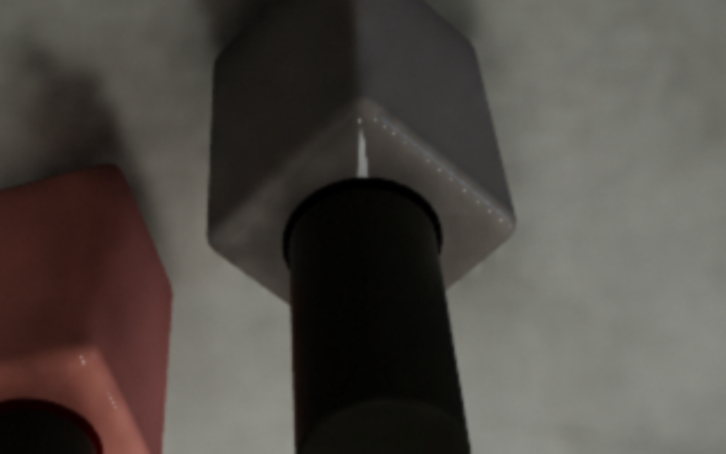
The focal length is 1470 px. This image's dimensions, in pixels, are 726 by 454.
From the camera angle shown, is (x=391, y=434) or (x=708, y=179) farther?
(x=708, y=179)

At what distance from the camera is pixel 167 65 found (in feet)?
0.668

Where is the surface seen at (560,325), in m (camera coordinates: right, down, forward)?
(0.031, 0.016, 0.238)

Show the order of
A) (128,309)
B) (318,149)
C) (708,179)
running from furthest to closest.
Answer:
(708,179) > (128,309) > (318,149)

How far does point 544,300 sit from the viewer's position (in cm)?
23.3

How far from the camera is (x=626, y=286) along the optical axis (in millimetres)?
234

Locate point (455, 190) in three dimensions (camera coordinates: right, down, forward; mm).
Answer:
(10, -4, 167)

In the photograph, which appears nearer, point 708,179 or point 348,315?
point 348,315

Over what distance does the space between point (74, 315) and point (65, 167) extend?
0.123 ft

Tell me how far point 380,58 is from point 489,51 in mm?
38

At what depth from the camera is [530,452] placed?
0.260m

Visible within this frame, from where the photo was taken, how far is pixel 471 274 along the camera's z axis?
22.8 cm

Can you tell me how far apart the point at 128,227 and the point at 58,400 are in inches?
1.37

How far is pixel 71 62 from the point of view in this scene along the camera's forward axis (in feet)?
0.667

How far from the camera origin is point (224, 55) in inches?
7.86

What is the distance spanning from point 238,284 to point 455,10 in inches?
2.20

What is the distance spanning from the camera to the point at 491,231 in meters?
0.170
